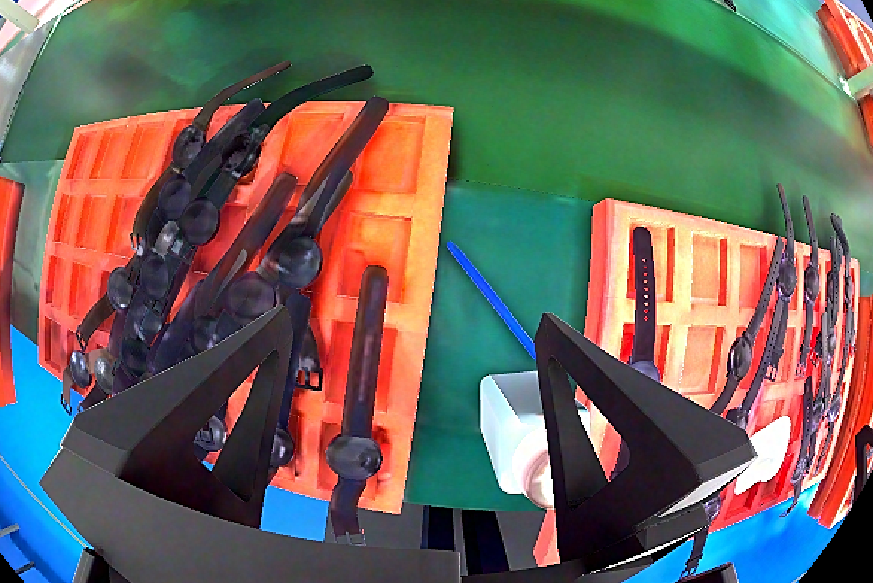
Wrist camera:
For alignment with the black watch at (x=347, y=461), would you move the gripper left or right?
Left.

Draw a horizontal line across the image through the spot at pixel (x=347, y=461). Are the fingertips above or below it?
Above.

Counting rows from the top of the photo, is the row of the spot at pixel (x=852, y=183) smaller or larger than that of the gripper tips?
Smaller.

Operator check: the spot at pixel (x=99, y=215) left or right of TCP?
Left.

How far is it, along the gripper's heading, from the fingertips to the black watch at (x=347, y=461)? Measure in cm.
2.8 centimetres.

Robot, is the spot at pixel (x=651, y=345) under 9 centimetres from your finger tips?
No.

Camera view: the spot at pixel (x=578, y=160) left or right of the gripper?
Right.

